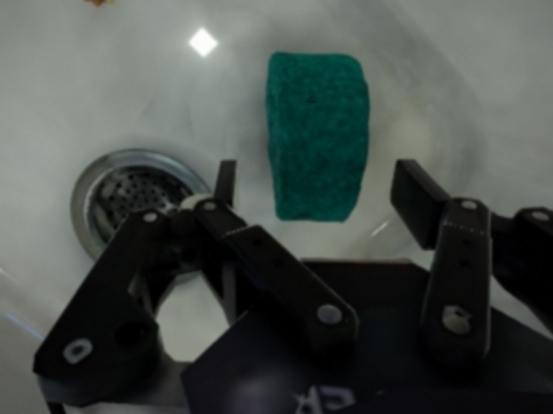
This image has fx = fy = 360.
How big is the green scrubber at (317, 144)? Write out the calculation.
Actual size ≈ 8.4 cm
Edges: (317, 53), (317, 221)
Size in the image = 221 - 53 = 168 px
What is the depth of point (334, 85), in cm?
16.4
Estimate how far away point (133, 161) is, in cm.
26.0
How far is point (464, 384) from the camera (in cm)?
6.6
